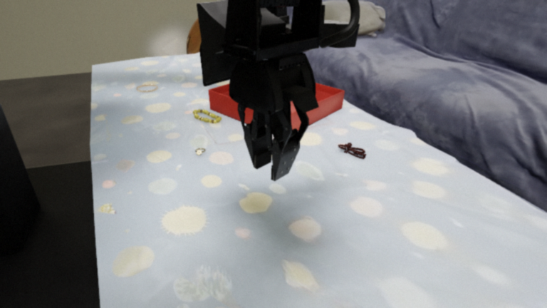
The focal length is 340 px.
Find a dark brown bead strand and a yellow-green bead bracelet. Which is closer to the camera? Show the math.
Dark brown bead strand: pixel (346, 146), depth ≈ 66.5 cm
Yellow-green bead bracelet: pixel (211, 120), depth ≈ 77.2 cm
Comparison: 66.5 < 77.2
Answer: dark brown bead strand
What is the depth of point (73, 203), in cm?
80.5
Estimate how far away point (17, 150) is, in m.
0.710
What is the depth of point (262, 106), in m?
0.352
